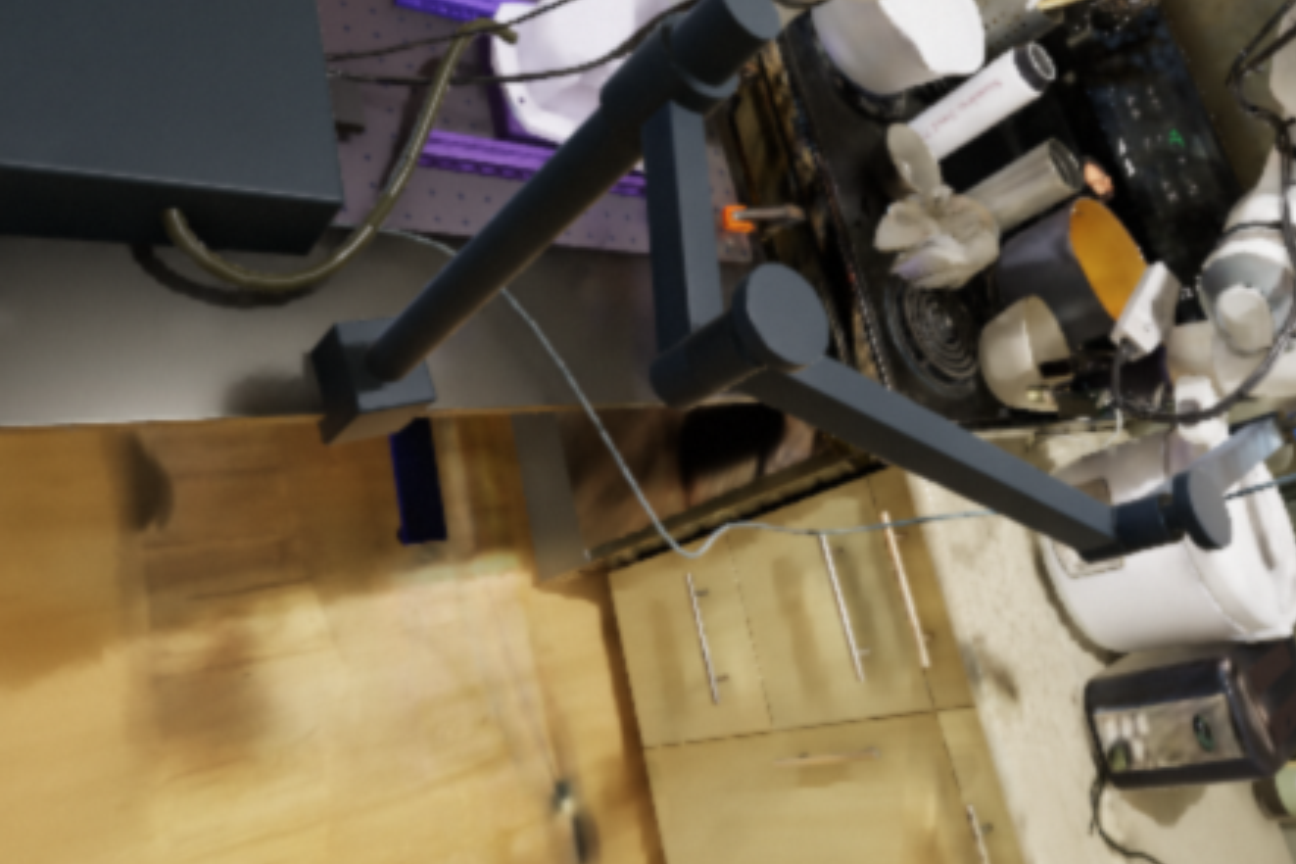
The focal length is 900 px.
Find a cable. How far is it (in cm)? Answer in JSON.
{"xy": [336, 263], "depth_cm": 67.3}
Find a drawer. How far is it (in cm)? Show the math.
Position in the image: (671, 621)
Edge pixels: (664, 552), (708, 737)
Span in the image = sqrt((708 - 664)^2 + (737 - 552)^2) = 190 px
True span: about 30.2 cm
Distance from the camera = focal length * true span / span in the image = 900 * 30.2 / 190 = 143.1 cm
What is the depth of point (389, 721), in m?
1.411
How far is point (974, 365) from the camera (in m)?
1.183
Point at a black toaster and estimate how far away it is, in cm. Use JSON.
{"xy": [1259, 727], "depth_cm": 101.9}
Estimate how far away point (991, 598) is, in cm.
111.0
